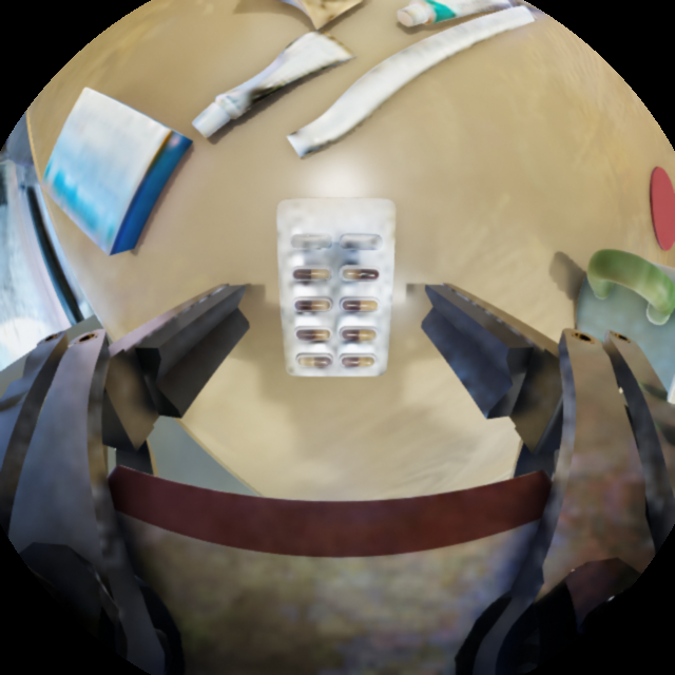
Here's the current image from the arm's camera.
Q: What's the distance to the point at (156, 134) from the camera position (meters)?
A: Looks like 0.079 m.
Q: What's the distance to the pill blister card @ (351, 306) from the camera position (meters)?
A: Looks like 0.135 m.
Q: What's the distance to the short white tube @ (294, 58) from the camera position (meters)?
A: Looks like 0.083 m.
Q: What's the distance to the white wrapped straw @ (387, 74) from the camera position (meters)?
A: Looks like 0.088 m.
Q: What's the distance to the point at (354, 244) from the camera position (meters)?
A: Looks like 0.126 m.
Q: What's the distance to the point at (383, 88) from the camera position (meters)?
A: Looks like 0.091 m.
